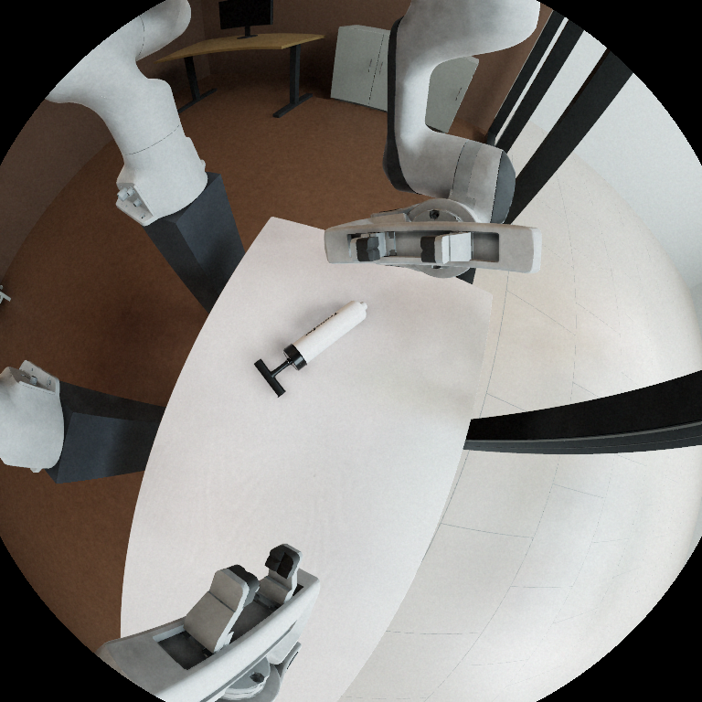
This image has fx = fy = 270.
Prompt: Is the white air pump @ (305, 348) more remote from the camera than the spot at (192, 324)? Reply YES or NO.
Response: NO

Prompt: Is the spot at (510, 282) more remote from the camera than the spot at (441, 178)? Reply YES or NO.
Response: YES

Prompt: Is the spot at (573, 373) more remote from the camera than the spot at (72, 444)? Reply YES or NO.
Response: YES

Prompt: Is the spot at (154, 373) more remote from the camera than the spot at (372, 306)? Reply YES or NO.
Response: YES

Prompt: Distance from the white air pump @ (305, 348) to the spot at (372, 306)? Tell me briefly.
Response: Roughly 13.9 cm in a straight line.

